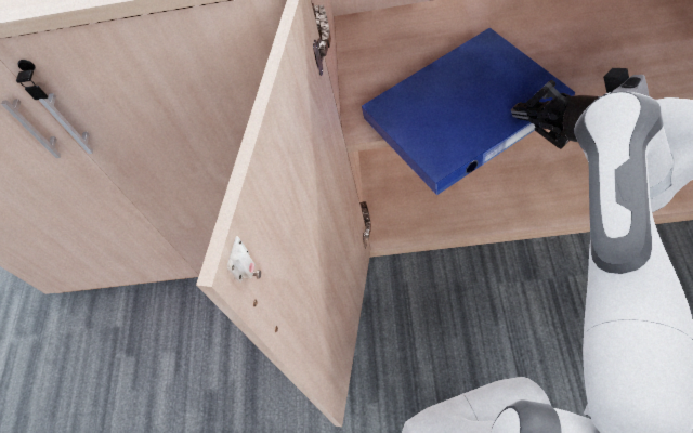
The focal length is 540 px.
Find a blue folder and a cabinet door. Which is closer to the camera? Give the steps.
Blue folder: at (450, 103), depth ~ 103.1 cm
Cabinet door: at (292, 277), depth ~ 77.0 cm
Comparison: 77.0 < 103.1
Closer to the camera: cabinet door
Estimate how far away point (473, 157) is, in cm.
96.2
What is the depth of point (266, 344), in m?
0.684
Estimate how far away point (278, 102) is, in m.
0.661
